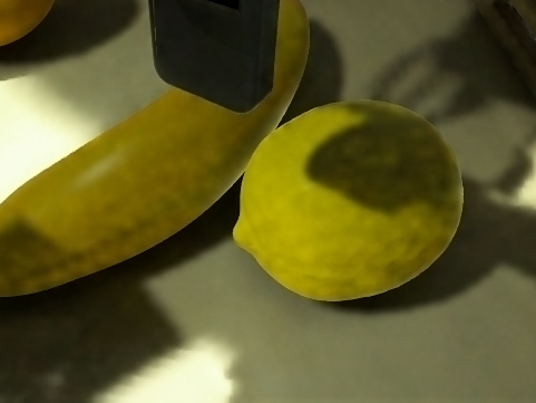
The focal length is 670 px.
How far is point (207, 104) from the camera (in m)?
0.20
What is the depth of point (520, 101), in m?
0.27
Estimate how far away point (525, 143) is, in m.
0.25
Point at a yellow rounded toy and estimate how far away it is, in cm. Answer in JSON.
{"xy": [300, 207], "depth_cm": 16.2}
